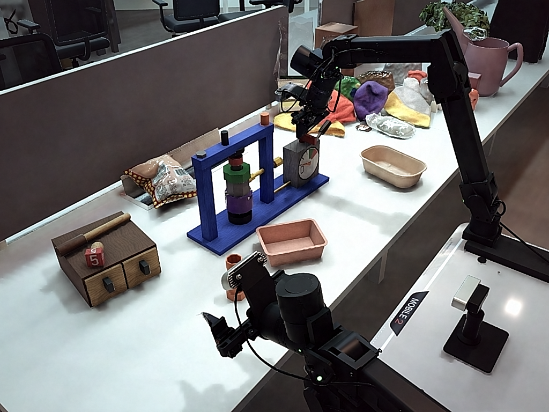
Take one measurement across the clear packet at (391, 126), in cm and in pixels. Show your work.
Actual size: about 16.5 cm
Edge pixels: (366, 117), (414, 134)
Apparent size = sqrt((414 - 366)^2 + (134 - 117)^2) = 51 px
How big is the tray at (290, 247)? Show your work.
Actual size: about 14.1 cm
Edge pixels: (262, 247), (324, 235)
Apparent size = sqrt((324 - 262)^2 + (247 - 235)^2) = 63 px
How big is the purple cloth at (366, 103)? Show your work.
Actual size: about 14.4 cm
Edge pixels: (358, 119), (378, 83)
Apparent size = sqrt((378 - 358)^2 + (119 - 83)^2) = 41 px
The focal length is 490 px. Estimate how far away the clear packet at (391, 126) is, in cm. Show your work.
Depth = focal length * actual size / apparent size = 490 * 16.5 / 51 = 158.5 cm
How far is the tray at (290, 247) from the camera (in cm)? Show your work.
Depth = focal length * actual size / apparent size = 490 * 14.1 / 63 = 109.7 cm
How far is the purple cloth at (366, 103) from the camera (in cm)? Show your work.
Depth = focal length * actual size / apparent size = 490 * 14.4 / 41 = 172.1 cm
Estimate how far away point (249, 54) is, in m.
1.589
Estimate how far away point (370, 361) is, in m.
0.604
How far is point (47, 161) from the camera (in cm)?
115.3
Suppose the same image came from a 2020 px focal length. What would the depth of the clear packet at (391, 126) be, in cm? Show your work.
Depth = focal length * actual size / apparent size = 2020 * 16.5 / 51 = 653.5 cm
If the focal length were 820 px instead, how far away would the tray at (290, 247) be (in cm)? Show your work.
Depth = focal length * actual size / apparent size = 820 * 14.1 / 63 = 183.5 cm
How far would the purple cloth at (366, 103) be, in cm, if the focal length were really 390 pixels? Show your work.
Depth = focal length * actual size / apparent size = 390 * 14.4 / 41 = 137.0 cm
